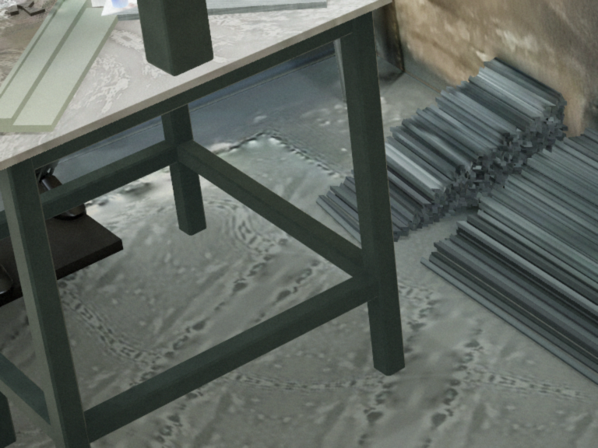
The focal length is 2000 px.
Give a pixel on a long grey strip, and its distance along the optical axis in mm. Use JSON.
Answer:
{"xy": [494, 294], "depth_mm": 3817}

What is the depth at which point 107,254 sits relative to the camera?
4.087m

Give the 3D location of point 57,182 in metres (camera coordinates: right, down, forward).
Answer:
(-0.509, -0.088, 4.222)

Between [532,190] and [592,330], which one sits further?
[532,190]

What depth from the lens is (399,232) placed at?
4.020m

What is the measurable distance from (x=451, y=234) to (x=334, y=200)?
0.307 meters

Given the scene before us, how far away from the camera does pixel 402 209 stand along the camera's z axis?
4.049 m

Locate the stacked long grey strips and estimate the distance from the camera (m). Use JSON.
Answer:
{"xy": [469, 264], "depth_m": 3.894}

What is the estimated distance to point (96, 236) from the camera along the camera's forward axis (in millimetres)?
4112

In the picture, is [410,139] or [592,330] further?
[410,139]

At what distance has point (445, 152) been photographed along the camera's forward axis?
408.4 cm

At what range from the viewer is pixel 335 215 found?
161.88 inches

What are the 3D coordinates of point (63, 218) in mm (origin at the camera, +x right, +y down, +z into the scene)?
(-491, -11, 4180)

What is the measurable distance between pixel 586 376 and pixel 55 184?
126.1cm

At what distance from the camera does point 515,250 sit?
3864 millimetres

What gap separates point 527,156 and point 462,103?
0.586 ft

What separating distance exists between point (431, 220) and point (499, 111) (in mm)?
275

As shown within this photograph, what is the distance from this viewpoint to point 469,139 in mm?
4103
